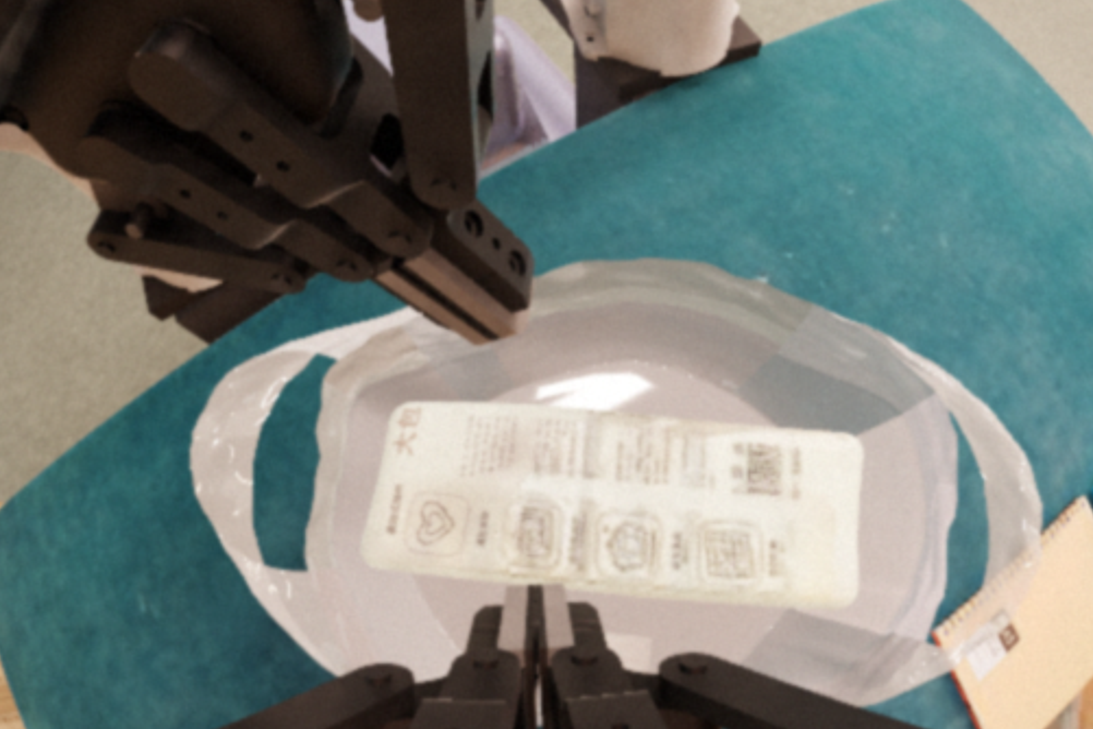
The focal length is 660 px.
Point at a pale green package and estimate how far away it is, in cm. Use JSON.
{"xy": [755, 538], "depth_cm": 34.0}
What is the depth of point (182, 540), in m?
0.524
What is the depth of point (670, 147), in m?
0.576
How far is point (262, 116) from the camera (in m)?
0.091
